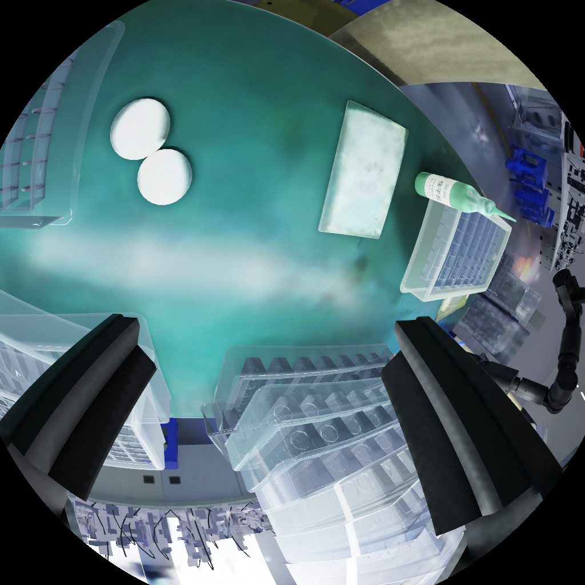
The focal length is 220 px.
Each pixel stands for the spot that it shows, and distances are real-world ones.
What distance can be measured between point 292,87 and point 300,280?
21.8 centimetres

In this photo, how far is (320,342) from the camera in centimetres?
36.1

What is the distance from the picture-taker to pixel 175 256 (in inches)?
7.97

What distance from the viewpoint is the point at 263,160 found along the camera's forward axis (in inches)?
7.17

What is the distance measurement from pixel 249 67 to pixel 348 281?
282 mm

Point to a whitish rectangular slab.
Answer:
(357, 184)

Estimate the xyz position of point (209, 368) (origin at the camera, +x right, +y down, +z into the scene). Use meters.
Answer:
(-0.123, 0.114, 0.307)

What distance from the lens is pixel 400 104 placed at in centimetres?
17.9

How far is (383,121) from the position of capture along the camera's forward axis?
0.186 meters

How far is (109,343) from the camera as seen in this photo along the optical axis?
46mm

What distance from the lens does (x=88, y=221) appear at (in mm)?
145

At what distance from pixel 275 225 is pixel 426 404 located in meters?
0.211

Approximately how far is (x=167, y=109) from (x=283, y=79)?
0.107 meters

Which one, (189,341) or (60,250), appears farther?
(189,341)

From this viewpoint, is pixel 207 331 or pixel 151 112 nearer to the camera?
pixel 151 112

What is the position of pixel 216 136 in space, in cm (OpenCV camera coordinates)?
(-6.6, -13.6, 15.5)

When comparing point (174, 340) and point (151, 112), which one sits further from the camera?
point (174, 340)

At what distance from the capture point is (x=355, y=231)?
25.8 cm
